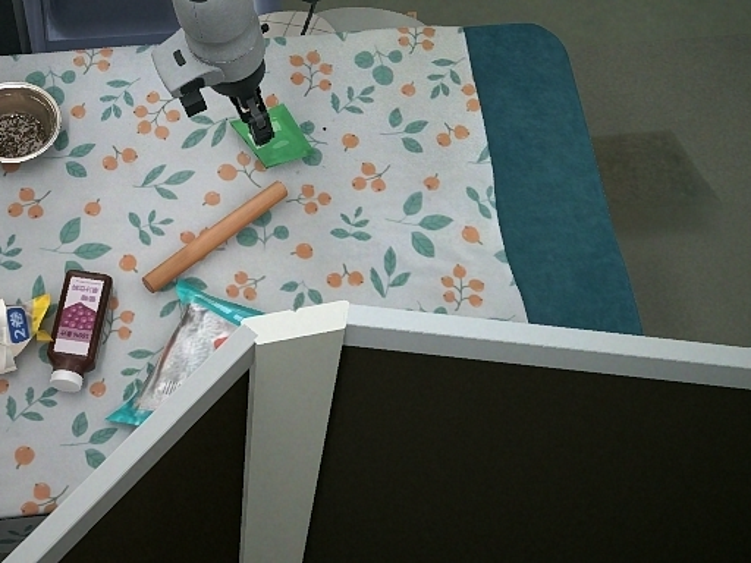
**Grasp planning: width of the dark bottle near (77, 295) in meters?**
0.07 metres

**In this picture, how far from the camera is the silver metal bowl in meters?**
2.07 metres

**So how far away from us is the dark bottle near (77, 295) in this picture in meters?**
1.93 metres

